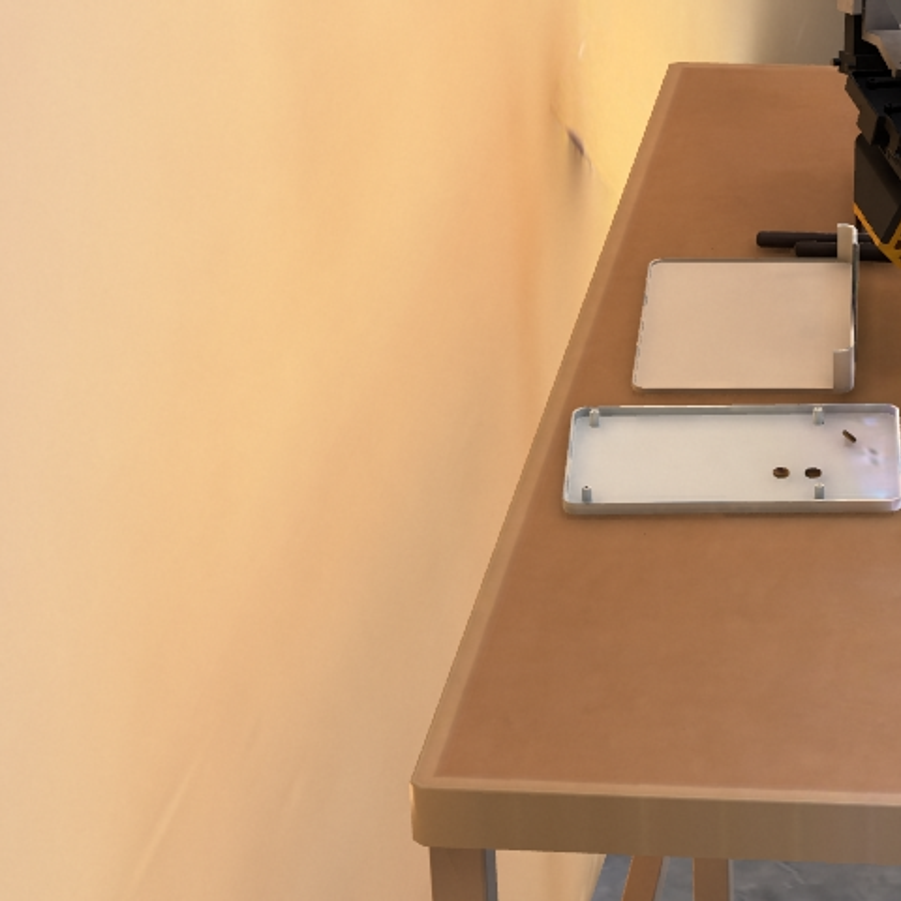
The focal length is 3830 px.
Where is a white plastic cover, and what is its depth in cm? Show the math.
Location: (648, 453)
Edges: (567, 460), (900, 457)
Size in pixels = √((900 - 567)² + (460 - 457)²) = 333 px
Physical size ≈ 17.0 cm
Distance from the camera = focal length · physical size / size in pixels = 3830 · 17.0 / 333 = 195.5 cm
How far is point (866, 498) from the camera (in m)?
1.911
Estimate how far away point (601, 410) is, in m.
1.999
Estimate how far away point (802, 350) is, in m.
2.070
